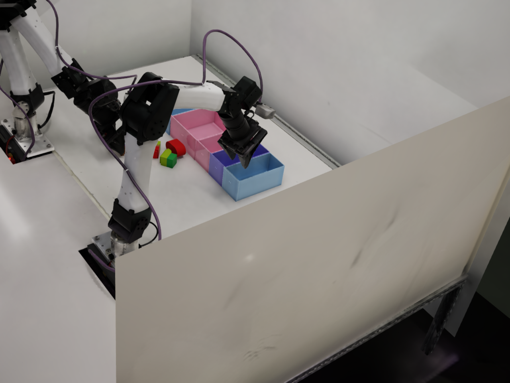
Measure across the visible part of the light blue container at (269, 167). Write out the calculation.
Real span ≈ 19.1 cm
Edge pixels: (221, 186), (284, 167)
Span in pixels = √((284 - 221)² + (186 - 167)²) = 66 px
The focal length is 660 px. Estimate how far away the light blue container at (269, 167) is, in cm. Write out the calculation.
Distance = focal length · real span / span in pixels = 660 · 19.1 / 66 = 191.0 cm
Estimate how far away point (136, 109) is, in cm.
142.2
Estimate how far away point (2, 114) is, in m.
2.10
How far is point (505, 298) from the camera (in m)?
2.80
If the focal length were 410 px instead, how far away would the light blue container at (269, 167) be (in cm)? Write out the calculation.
Distance = focal length · real span / span in pixels = 410 · 19.1 / 66 = 118.7 cm
